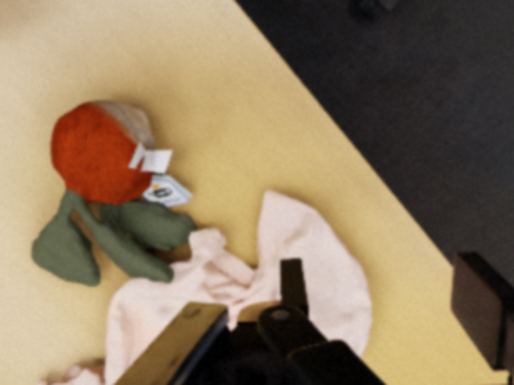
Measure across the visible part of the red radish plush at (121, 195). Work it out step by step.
Actual span ≈ 13.2 cm
Opposite edges: (110, 259), (137, 105)
Span in the image = √((137 - 110)² + (259 - 105)²) = 156 px
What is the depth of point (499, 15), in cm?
109.9
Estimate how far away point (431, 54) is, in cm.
112.3
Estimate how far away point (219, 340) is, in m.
0.113
